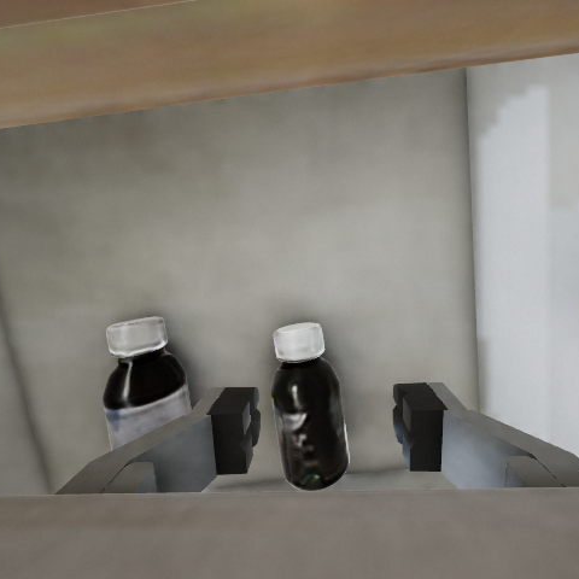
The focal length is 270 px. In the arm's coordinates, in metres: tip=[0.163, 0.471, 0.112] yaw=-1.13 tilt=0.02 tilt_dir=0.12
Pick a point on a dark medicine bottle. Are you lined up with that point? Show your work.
Dark medicine bottle: at (298, 396)
Where the gripper would land: (322, 323)
Gap right in the picture ~ -0.015 m
Gap up in the picture ~ -0.033 m
Picture right, in the arm's axes = (cos(yaw), sin(yaw)) = (cos(-1.13), sin(-1.13)) = (0.427, -0.904)
Picture up, in the arm's axes = (-sin(yaw), cos(yaw)) = (0.904, 0.427)
Move = gap right * picture right + gap up * picture up = -0.015 * (0.427, -0.904) + (-0.033) * (0.904, 0.427) = (-0.036, -0.001) m
New position = tip + move = (0.163, 0.471) + (-0.036, -0.001) = (0.127, 0.470) m
Length of the move = sqrt((-0.036)**2 + (-0.001)**2) = 0.036 m
Lined up (within 0.02 m)? 0.036 >= 0.02, so no
